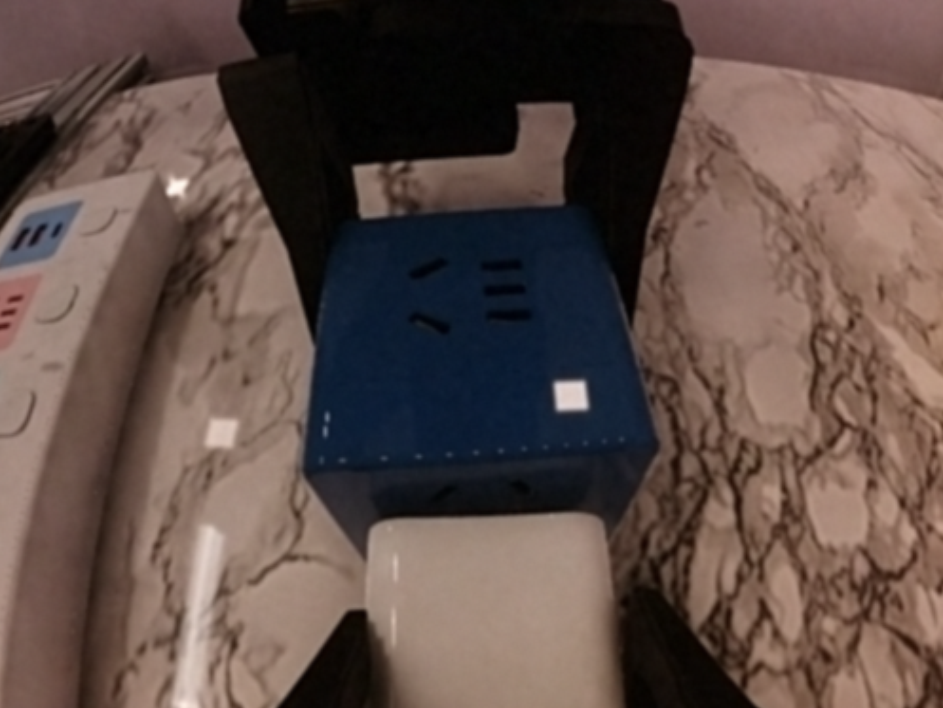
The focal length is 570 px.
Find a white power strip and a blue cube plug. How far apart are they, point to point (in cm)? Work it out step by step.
White power strip: at (2, 572), depth ≈ 9.5 cm
Blue cube plug: at (414, 424), depth ≈ 8.9 cm
Offset across the image ≈ 11.2 cm
Depth offset = 9.5 - 8.9 = 0.6 cm
Distance = √(offset across the image² + depth offset²) = √(11.2² + 0.6²) = 11.2 cm
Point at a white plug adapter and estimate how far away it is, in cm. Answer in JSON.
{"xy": [494, 670], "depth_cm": 7.7}
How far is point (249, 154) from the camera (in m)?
0.112
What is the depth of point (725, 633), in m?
0.117
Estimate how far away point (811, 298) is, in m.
0.185
